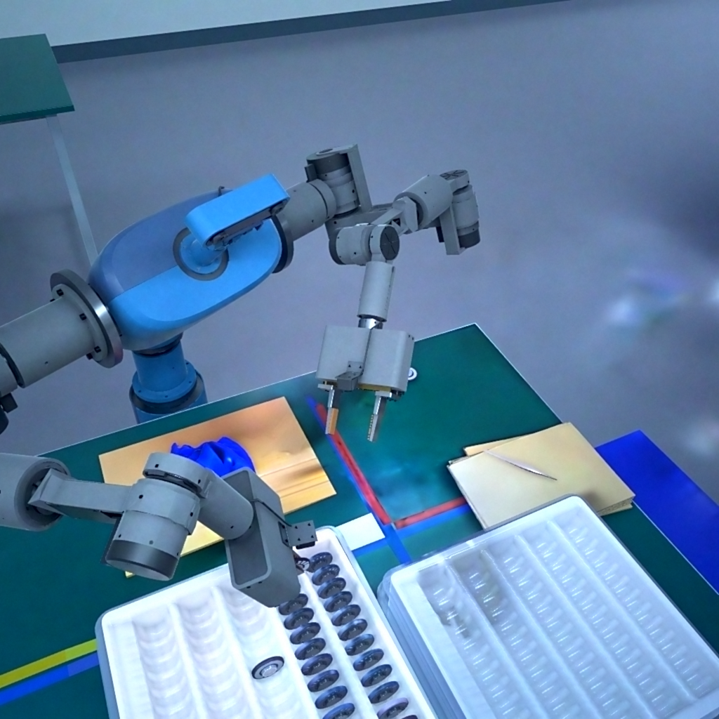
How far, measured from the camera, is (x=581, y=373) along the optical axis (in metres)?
2.485

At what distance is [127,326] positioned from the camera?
3.301ft

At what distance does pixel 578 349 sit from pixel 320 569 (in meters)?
1.942

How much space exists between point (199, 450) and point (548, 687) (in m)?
0.649

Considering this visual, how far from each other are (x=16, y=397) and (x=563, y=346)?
2.028 meters

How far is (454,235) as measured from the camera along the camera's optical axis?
4.106 ft

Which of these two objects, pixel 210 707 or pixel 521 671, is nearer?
pixel 210 707

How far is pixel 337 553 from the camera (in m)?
0.917

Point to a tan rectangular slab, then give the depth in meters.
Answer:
(545, 449), 1.172 meters

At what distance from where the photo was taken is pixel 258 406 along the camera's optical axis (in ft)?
4.138

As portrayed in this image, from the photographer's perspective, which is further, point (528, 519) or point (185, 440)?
point (185, 440)

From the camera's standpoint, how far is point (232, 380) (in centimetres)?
241.7

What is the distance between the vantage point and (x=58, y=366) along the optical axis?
98.3cm

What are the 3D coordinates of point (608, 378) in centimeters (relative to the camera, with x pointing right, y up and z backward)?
(92.4, -7.2, -246.6)

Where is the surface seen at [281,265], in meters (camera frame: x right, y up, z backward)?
(-0.145, 0.174, -1.229)

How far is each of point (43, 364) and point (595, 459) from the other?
0.906 meters

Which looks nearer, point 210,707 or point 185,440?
point 210,707

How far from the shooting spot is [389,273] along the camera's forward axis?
1001mm
